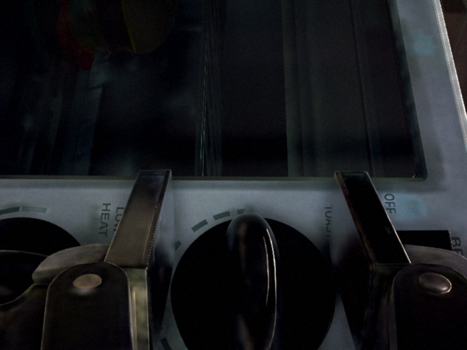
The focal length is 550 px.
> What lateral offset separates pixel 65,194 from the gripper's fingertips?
Just about 4.5 centimetres left.
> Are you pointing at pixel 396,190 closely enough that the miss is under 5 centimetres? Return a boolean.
True
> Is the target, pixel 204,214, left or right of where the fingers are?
I'm going with left.
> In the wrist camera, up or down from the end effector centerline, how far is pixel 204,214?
Nudge it 0.5 centimetres down.
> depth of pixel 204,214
It's roughly 13.3 centimetres from the lens.
